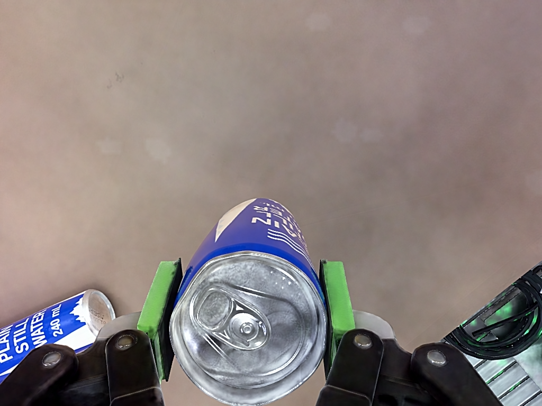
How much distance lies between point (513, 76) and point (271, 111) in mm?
233

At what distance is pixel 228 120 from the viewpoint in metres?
0.43

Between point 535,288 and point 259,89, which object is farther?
point 535,288

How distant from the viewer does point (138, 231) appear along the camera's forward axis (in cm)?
45.1

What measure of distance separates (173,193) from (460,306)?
31.5cm

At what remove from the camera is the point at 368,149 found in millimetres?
440

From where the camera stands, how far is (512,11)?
1.377ft

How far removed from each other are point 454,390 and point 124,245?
394mm

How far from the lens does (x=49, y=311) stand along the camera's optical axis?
16.75 inches

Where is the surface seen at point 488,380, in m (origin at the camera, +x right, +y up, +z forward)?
(0.307, -0.250, 0.634)

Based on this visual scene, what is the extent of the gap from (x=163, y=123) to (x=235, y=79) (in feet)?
0.27

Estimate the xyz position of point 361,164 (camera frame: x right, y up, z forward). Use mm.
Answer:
(89, 38, 442)

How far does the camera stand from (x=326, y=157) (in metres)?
0.44

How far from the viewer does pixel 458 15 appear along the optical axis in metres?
0.42

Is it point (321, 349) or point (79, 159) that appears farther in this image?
point (79, 159)

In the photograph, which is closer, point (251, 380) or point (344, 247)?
point (251, 380)

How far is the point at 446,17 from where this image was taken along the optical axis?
42.0cm
